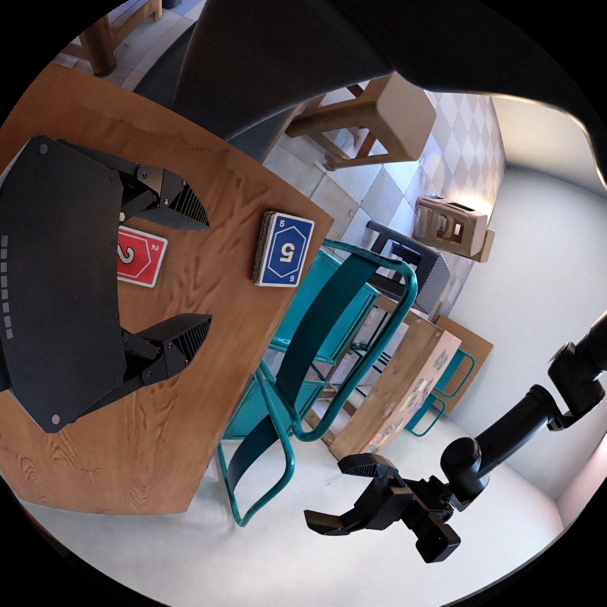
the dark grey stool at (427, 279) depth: 103 centimetres
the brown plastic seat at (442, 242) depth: 145 centimetres
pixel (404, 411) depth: 104 centimetres
